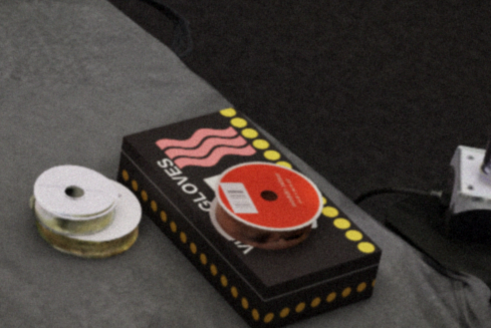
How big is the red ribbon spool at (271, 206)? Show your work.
Real size ~ 9.5 cm
Edges: (215, 193), (317, 218)
Apparent size = sqrt((317 - 215)**2 + (218 - 193)**2) = 105 px
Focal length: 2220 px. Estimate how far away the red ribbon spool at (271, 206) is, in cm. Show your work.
Depth = focal length * real size / apparent size = 2220 * 9.5 / 105 = 200.9 cm
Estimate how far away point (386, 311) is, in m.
2.048
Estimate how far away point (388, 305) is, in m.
2.055
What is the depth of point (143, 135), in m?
2.110
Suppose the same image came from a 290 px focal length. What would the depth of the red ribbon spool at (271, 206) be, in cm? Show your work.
Depth = focal length * real size / apparent size = 290 * 9.5 / 105 = 26.2 cm
